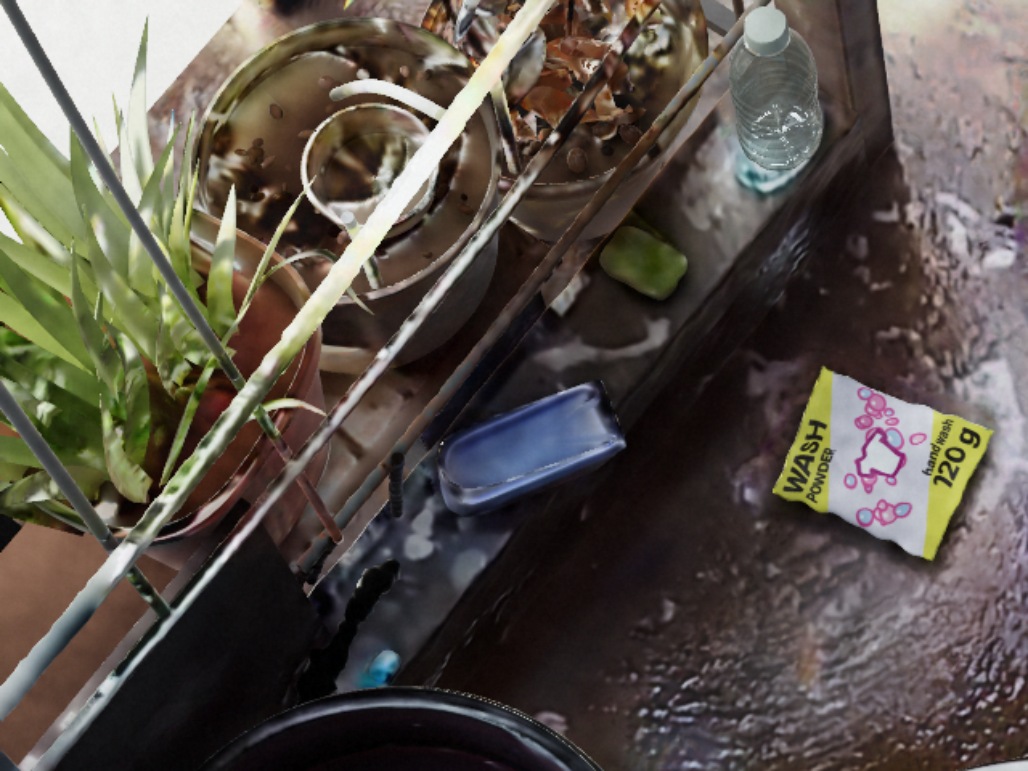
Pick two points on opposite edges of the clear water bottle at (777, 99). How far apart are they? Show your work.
Real size ≈ 5.8 cm
Edges: (734, 105), (817, 95)
Apparent size = √((817 − 734)² + (105 − 95)²) = 84 px
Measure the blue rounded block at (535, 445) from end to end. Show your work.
Real size ≈ 13.0 cm
Edges: (440, 483), (616, 415)
Apparent size = √((616 − 440)² + (483 − 415)²) = 189 px
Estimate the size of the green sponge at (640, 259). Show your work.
Real size ≈ 5.8 cm
Edges: (608, 243), (679, 280)
Apparent size = √((679 − 608)² + (280 − 243)²) = 80 px
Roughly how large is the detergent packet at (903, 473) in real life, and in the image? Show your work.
Real size ≈ 12.7 cm
Edges: (798, 431), (961, 496)
Apparent size = √((961 − 798)² + (496 − 431)²) = 175 px
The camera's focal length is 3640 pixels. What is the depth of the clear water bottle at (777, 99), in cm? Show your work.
Depth = focal length × real size / apparent size = 3640 × 5.8 / 84 = 251.3 cm
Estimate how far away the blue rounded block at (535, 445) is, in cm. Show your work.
Depth = focal length × real size / apparent size = 3640 × 13.0 / 189 = 250.4 cm
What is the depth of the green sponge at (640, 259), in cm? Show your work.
Depth = focal length × real size / apparent size = 3640 × 5.8 / 80 = 263.9 cm
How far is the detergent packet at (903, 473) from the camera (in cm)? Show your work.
Depth = focal length × real size / apparent size = 3640 × 12.7 / 175 = 264.2 cm
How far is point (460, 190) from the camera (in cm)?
236.9
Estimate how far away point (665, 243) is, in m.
2.56
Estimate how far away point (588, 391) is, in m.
2.52
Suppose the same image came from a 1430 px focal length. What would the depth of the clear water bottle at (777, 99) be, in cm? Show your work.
Depth = focal length × real size / apparent size = 1430 × 5.8 / 84 = 98.7 cm
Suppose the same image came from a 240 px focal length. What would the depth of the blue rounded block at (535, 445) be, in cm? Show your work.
Depth = focal length × real size / apparent size = 240 × 13.0 / 189 = 16.5 cm
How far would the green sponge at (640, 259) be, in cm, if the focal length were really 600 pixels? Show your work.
Depth = focal length × real size / apparent size = 600 × 5.8 / 80 = 43.5 cm
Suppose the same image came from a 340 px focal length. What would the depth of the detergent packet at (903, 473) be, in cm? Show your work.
Depth = focal length × real size / apparent size = 340 × 12.7 / 175 = 24.7 cm
